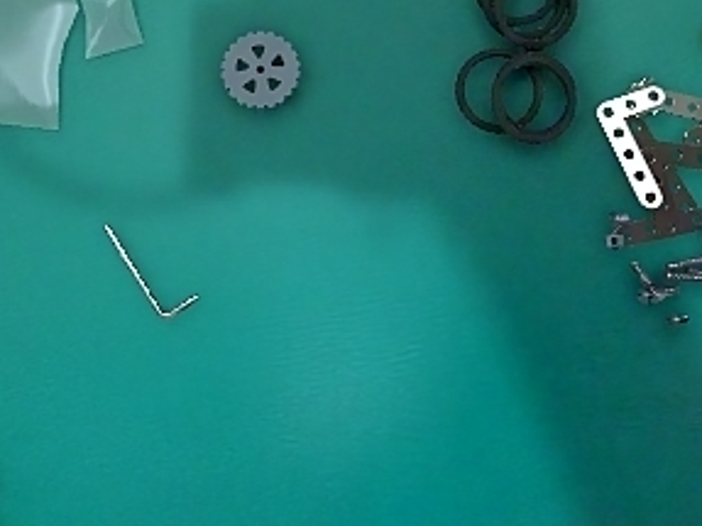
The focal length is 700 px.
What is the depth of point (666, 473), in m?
0.284
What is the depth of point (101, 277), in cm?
30.2
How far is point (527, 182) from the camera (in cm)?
30.0
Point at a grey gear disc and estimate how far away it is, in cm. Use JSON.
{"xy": [231, 59], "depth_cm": 30.5}
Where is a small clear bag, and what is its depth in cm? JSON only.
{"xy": [103, 25], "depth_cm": 31.0}
